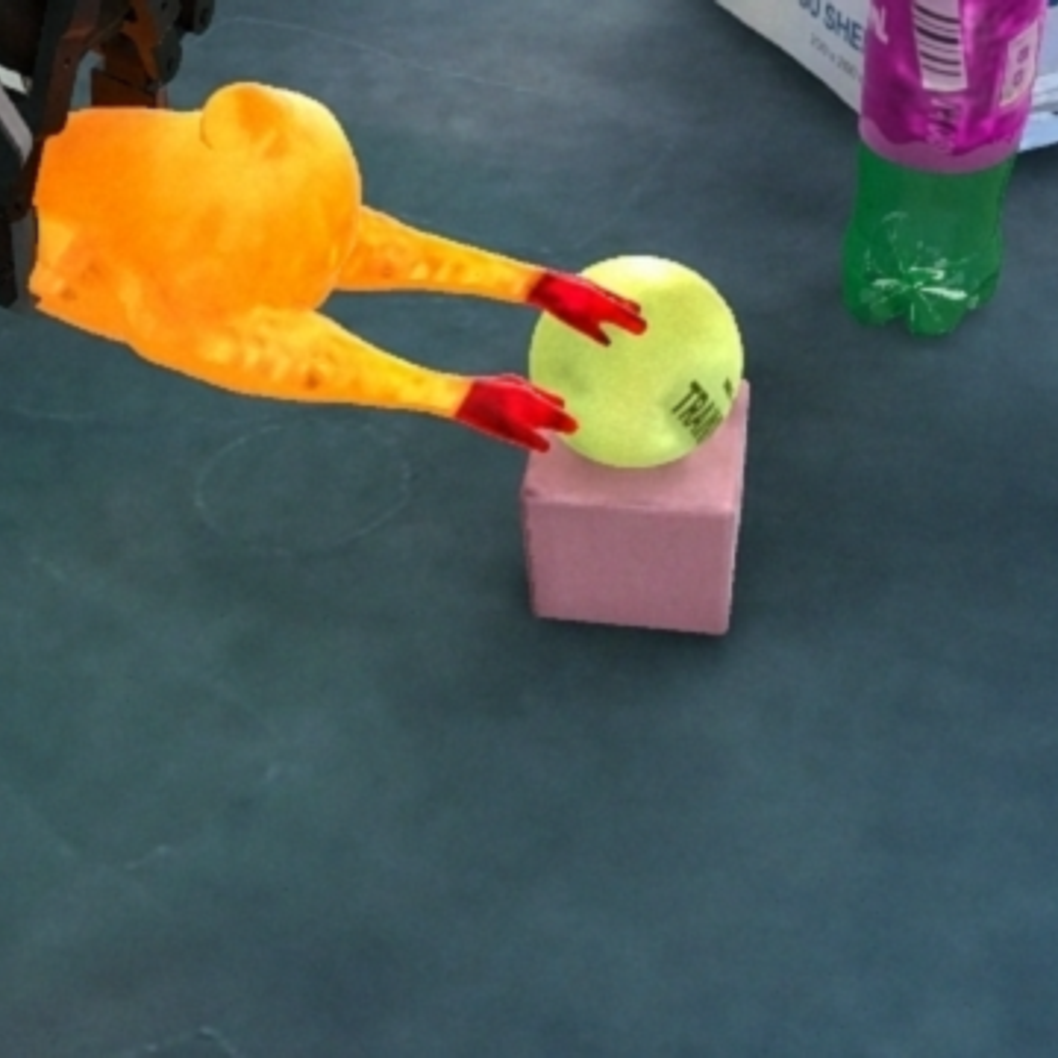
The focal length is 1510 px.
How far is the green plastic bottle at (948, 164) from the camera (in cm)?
56.3
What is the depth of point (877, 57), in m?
0.563
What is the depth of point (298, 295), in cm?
40.4
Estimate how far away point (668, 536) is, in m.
0.492
